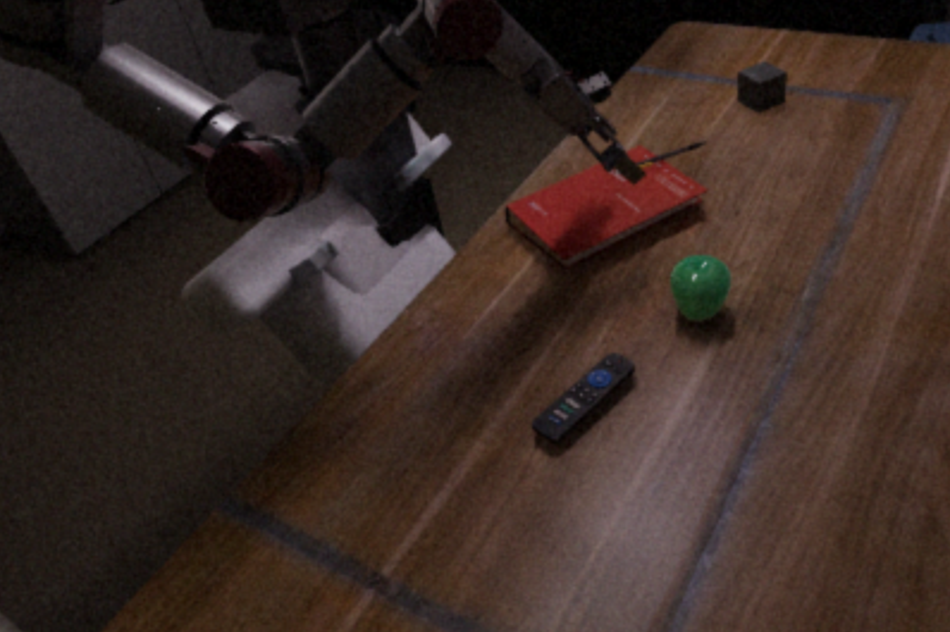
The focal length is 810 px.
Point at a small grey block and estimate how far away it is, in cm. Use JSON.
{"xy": [753, 91], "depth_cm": 130.3}
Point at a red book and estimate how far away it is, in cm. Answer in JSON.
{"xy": [571, 203], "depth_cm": 113.9}
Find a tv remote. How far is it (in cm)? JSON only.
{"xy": [566, 413], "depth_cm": 87.5}
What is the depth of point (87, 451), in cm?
218.4
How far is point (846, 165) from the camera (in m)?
1.167
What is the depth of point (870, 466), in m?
0.788
